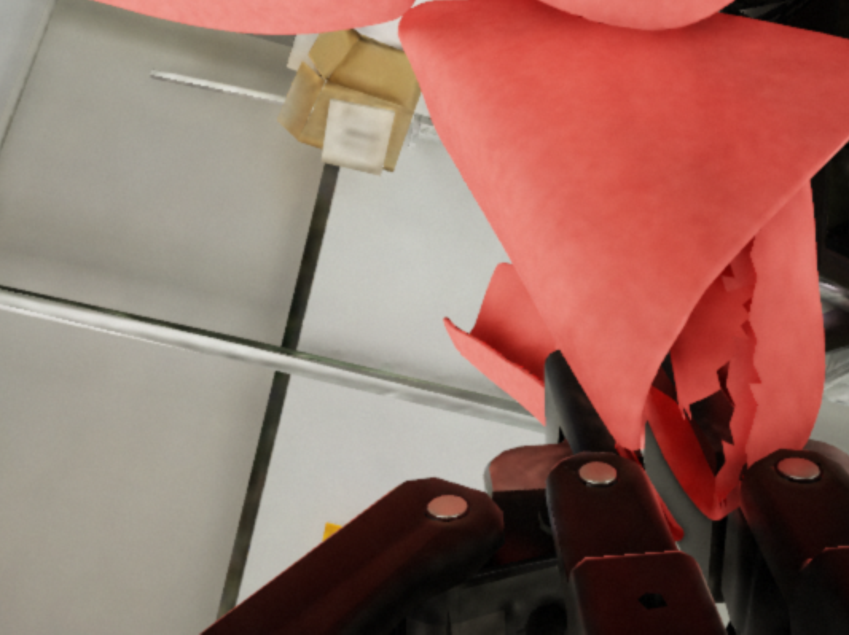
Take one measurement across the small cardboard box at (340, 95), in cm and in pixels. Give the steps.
Physical size: about 20.8 cm
Edge pixels: (294, 76), (409, 125)
Size in pixels = sqrt((409 - 294)^2 + (125 - 76)^2) = 125 px
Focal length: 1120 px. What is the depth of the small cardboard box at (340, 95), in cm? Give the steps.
Depth = focal length * physical size / size in pixels = 1120 * 20.8 / 125 = 186.4 cm
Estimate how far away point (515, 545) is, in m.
0.124
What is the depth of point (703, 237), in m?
0.116
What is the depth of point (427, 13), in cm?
16.2
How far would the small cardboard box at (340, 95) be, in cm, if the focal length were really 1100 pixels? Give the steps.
Depth = focal length * physical size / size in pixels = 1100 * 20.8 / 125 = 183.0 cm
